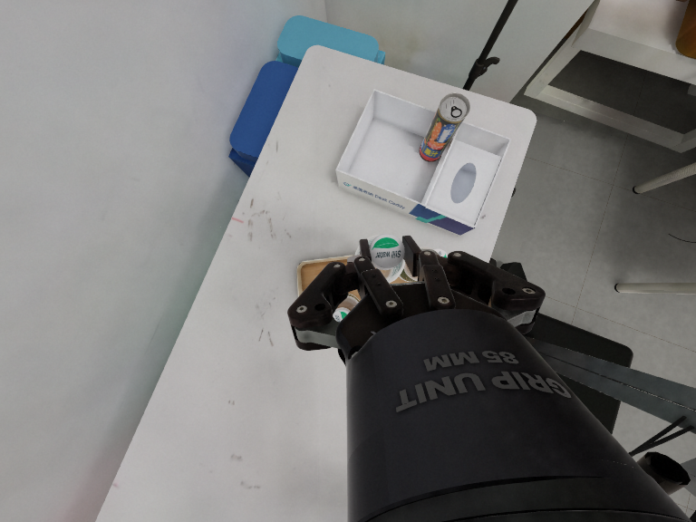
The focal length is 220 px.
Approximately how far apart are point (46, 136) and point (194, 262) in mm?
404

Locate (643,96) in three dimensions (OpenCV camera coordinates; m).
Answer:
(1.416, -0.787, 1.067)

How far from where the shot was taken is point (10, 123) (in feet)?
0.929

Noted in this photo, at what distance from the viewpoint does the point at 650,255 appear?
990 mm

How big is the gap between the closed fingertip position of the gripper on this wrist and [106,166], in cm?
51.6

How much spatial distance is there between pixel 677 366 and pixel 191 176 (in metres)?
1.932

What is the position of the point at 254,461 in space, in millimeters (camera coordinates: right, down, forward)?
(-201, 430, 477)

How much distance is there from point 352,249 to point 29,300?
0.556m

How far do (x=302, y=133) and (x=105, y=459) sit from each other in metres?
1.046

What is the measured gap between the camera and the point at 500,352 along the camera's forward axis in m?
0.061

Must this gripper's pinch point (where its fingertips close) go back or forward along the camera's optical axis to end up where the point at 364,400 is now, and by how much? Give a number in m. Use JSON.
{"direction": "back", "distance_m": 0.141}

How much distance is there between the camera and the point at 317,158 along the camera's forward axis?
54.4 centimetres

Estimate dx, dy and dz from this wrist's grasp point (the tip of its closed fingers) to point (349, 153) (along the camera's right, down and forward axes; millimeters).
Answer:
(-32, -221, 276)

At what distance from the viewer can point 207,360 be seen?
504mm

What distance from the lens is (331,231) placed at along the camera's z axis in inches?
20.58

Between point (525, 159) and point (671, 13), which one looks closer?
point (671, 13)

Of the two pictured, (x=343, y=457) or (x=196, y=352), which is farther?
(x=196, y=352)

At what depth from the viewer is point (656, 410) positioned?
449 millimetres

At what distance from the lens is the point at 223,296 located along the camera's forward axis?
1.699 ft

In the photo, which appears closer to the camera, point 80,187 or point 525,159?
point 80,187

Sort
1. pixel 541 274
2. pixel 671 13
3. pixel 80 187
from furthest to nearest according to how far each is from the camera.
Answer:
pixel 541 274 → pixel 671 13 → pixel 80 187

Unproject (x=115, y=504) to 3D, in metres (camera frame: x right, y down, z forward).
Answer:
(-0.501, 0.525, 0.481)

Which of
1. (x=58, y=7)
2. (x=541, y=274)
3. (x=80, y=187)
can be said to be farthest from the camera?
(x=541, y=274)

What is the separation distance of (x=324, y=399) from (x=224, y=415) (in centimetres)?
22.5

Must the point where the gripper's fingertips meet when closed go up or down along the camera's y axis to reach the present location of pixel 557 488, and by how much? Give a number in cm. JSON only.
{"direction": "down", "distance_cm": 5.1}

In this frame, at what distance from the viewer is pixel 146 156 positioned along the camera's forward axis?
44.4 centimetres

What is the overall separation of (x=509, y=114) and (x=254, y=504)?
104.3 cm
